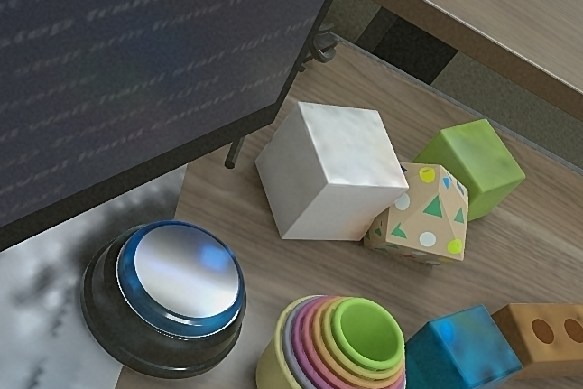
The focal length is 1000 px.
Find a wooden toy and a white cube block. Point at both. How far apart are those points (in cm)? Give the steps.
Wooden toy: at (432, 194), depth ≈ 65.1 cm
White cube block: at (313, 168), depth ≈ 61.1 cm
Difference in the image plane ≈ 7.6 cm
Depth difference = 65.1 - 61.1 = 4.0 cm
Distance = √(difference in the image plane² + depth difference²) = √(7.6² + 4.0²) = 8.6 cm
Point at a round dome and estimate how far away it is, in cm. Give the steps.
Pixel: (196, 316)
Edges: (80, 299), (246, 299)
Apparent size = 246 - 80 = 166 px
Physical size ≈ 8.8 cm
Distance = focal length × physical size / apparent size = 1000 × 8.8 / 166 = 53.0 cm
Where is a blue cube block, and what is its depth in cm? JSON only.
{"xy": [453, 355], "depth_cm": 59.6}
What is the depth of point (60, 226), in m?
0.56
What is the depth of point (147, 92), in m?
0.40
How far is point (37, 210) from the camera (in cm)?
40.1
